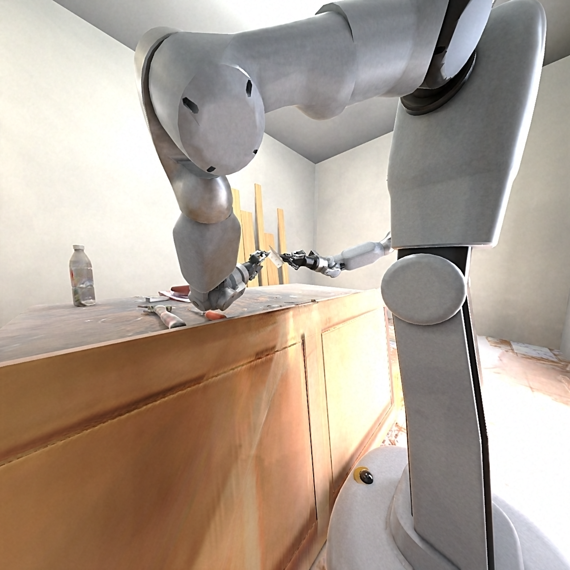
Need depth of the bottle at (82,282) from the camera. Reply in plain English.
Its depth is about 70.6 centimetres.
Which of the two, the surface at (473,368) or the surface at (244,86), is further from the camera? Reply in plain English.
I'd go with the surface at (473,368).
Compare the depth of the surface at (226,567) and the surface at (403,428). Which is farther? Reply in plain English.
The surface at (403,428) is more distant.
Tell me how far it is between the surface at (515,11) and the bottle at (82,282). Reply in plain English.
About 121.2 centimetres, straight-line.
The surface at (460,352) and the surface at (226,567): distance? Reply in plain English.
About 66.4 centimetres apart.
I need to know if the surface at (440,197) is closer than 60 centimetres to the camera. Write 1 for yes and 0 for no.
1
